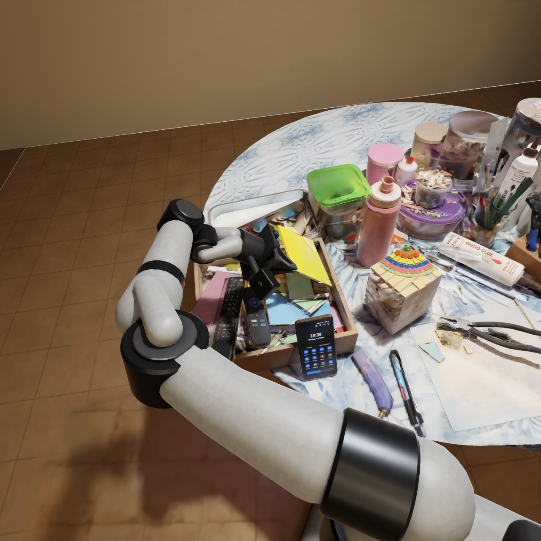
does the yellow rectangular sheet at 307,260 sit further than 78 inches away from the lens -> no
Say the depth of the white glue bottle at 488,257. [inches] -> 33.9 inches
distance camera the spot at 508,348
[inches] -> 30.6 inches
